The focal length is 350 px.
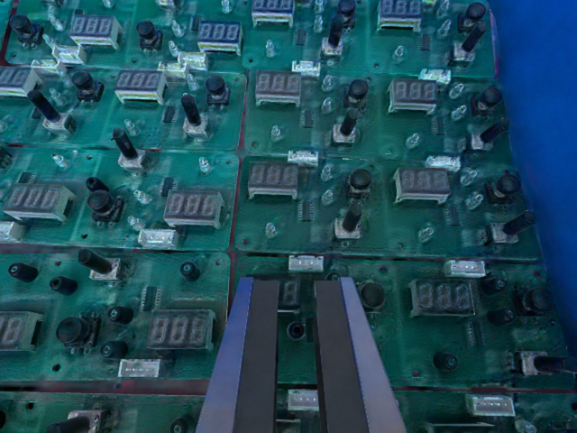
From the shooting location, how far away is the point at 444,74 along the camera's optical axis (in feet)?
0.62

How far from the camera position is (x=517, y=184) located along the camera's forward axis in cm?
16.1

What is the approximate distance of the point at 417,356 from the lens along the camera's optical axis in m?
0.14

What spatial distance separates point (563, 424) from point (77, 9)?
311 mm

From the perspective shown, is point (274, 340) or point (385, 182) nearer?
point (274, 340)

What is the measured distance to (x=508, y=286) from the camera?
0.15 m

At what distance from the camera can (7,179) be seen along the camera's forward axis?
0.17 m

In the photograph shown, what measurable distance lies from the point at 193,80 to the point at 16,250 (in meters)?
0.12

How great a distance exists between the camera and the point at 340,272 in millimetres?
154

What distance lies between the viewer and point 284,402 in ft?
0.45

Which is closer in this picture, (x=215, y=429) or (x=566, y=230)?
(x=215, y=429)

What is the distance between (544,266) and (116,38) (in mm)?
249

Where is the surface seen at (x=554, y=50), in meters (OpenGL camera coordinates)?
(0.121, 0.076, -0.160)

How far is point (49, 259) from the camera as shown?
0.502 feet

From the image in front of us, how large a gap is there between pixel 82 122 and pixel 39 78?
3.9 centimetres

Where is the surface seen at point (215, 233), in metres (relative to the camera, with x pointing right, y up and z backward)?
(-0.032, -0.007, -0.156)

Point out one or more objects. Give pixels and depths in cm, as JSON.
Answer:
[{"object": "circuit panel", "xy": [407, 209], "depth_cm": 16.7}]

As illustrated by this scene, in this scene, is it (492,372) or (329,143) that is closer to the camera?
(492,372)
